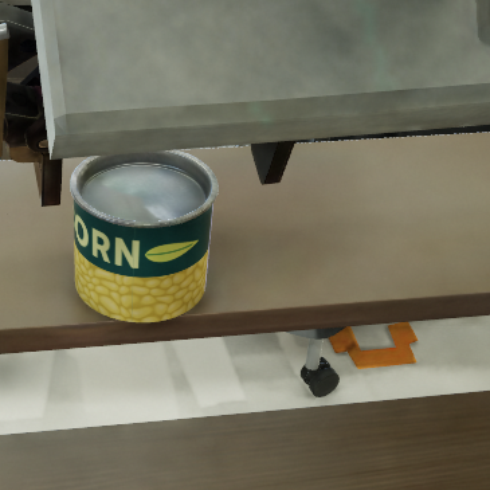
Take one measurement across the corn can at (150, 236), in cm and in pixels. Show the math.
Real span: about 6.2 cm
Edge pixels: (74, 241), (210, 233)
Span in pixels = sqrt((210 - 74)^2 + (241 - 233)^2) = 136 px
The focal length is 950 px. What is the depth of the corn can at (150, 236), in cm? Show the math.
Depth = focal length * real span / span in pixels = 950 * 6.2 / 136 = 43.3 cm
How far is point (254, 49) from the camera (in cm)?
19.0
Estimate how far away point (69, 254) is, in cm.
47.6
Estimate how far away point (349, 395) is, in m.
1.570
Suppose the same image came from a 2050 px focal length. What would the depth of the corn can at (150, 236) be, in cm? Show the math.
Depth = focal length * real span / span in pixels = 2050 * 6.2 / 136 = 93.5 cm
